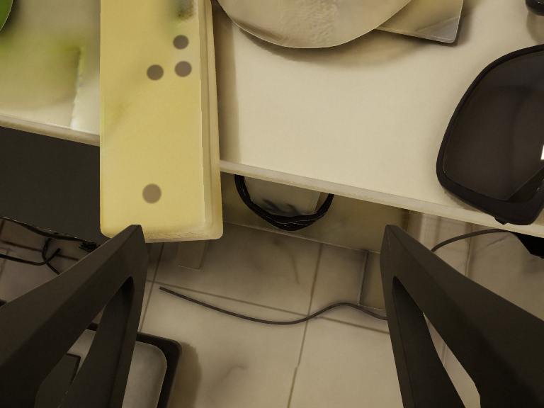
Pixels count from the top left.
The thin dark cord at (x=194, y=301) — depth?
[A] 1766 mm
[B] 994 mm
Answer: [B]
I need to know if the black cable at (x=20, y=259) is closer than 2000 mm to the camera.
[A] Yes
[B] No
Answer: [A]
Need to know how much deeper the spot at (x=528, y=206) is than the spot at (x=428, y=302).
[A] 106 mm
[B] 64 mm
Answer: [B]
